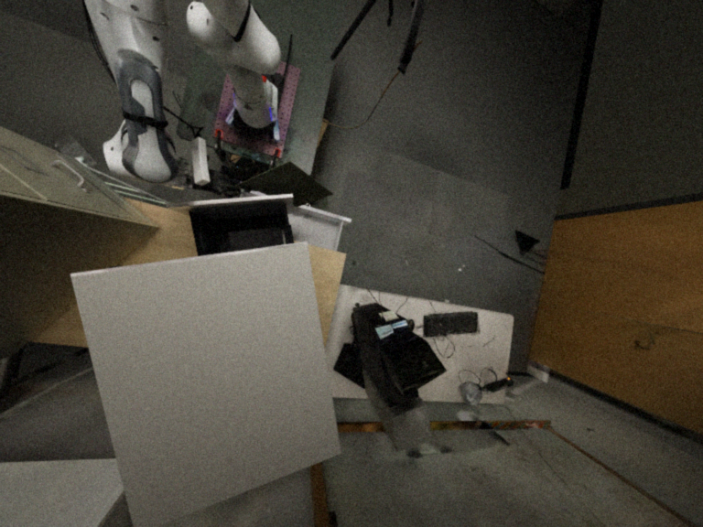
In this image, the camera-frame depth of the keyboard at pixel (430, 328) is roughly 59.9 in.
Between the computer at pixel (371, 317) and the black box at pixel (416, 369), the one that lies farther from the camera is the computer.
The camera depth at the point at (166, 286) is 14.9 in.
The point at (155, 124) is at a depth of 17.4 in.
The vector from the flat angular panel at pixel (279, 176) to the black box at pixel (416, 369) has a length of 36.3 in.
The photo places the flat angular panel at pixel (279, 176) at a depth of 29.4 in.
